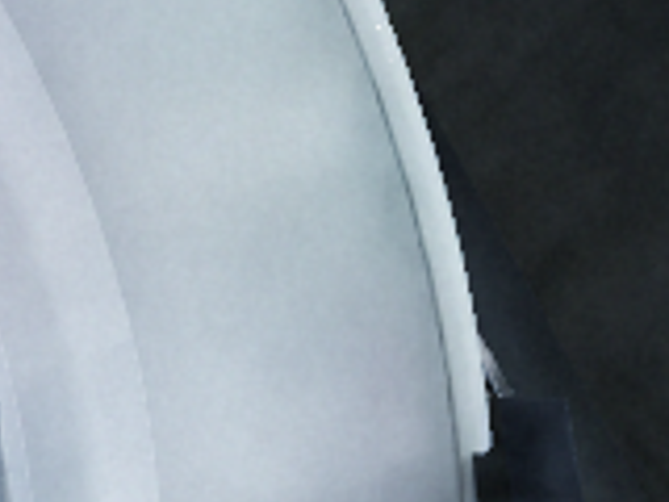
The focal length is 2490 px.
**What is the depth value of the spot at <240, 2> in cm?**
Maybe 16.2cm.

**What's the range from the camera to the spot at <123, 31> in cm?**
16.5cm from the camera.

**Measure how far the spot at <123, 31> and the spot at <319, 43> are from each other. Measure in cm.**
1.4cm or so.

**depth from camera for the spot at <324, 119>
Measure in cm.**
16.4cm or so.

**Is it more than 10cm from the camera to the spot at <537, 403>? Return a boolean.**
True

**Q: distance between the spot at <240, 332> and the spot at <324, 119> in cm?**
I'd say 1.7cm.

